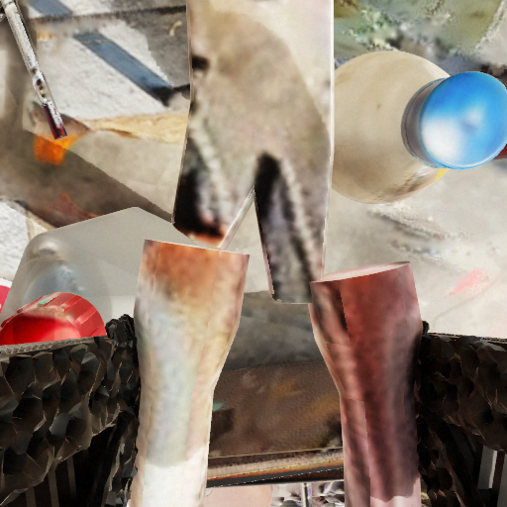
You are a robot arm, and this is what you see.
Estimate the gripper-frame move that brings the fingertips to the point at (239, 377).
1.7 centimeters left, 16.5 centimeters down, 28.2 centimeters forward
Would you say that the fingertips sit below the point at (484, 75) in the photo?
Yes
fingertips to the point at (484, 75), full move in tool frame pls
6.4 centimeters right, 6.1 centimeters up, 6.0 centimeters forward
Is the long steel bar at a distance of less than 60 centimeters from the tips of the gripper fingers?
Yes
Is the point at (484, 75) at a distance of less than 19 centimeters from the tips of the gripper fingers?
Yes
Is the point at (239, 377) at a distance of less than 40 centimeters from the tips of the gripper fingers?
Yes
